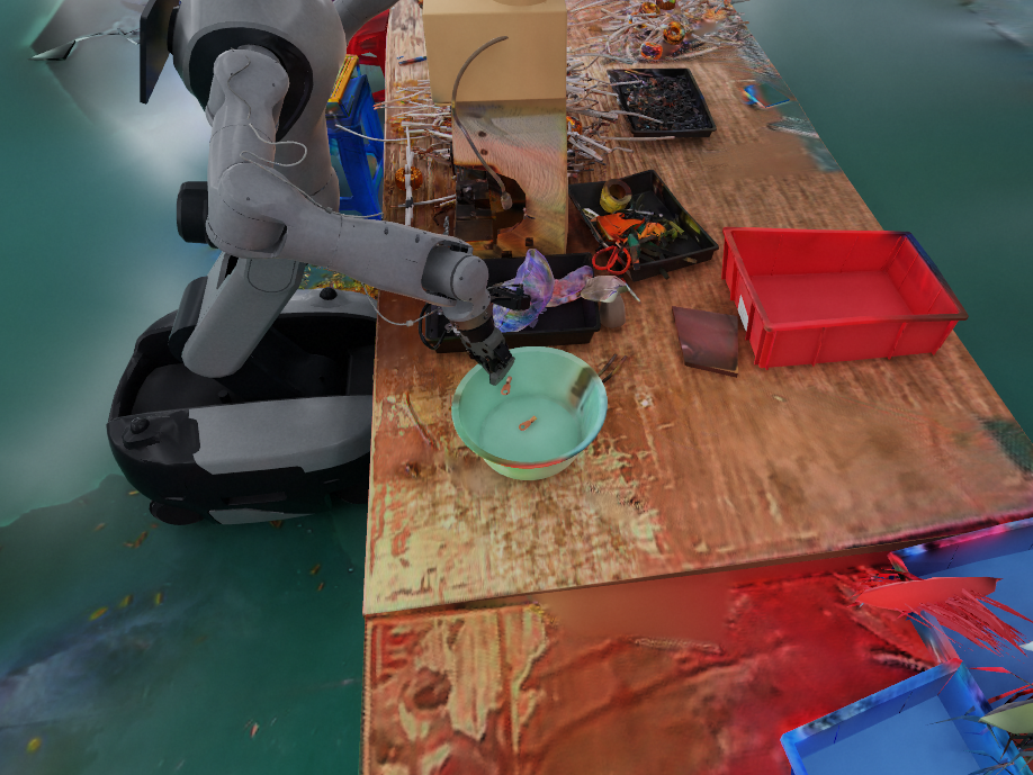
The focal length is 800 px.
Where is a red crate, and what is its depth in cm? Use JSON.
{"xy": [786, 288], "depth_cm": 179.4}
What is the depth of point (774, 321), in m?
1.716
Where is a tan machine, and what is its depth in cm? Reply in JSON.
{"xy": [473, 19], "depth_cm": 142.4}
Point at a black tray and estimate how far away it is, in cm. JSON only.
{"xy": [694, 245], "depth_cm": 190.0}
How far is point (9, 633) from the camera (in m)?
1.897
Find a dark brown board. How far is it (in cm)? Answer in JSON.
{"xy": [708, 347], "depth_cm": 164.2}
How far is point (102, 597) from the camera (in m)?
1.973
